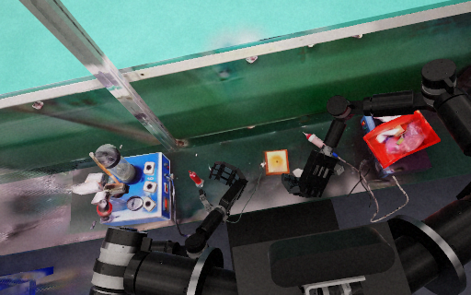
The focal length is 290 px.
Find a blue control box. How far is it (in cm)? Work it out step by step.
Pixel: (125, 185)
Edges: (82, 183), (169, 188)
Size in the image = sqrt((169 - 82)^2 + (188 - 183)^2) = 87 px
Actual size: about 32.1 cm
Depth = focal length * actual size / size in the image = 290 * 32.1 / 87 = 107.0 cm
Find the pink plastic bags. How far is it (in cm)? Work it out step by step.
Pixel: (410, 139)
Edges: (386, 152), (421, 130)
Size in the image = sqrt((421 - 386)^2 + (152 - 130)^2) = 41 px
Actual size: about 14.8 cm
Depth = focal length * actual size / size in the image = 290 * 14.8 / 41 = 104.7 cm
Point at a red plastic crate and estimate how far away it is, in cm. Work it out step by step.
Pixel: (379, 148)
Edges: (392, 120), (409, 154)
Size in the image = sqrt((409 - 392)^2 + (154 - 120)^2) = 38 px
Actual size: about 13.8 cm
Depth = focal length * actual size / size in the image = 290 * 13.8 / 38 = 105.3 cm
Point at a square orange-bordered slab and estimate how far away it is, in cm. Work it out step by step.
Pixel: (277, 159)
Edges: (272, 151), (275, 175)
Size in the image = sqrt((275 - 272)^2 + (175 - 151)^2) = 24 px
Actual size: about 10.2 cm
Depth = focal length * actual size / size in the image = 290 * 10.2 / 24 = 123.2 cm
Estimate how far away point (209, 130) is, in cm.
132.7
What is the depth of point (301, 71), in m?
1.38
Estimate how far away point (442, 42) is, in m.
1.34
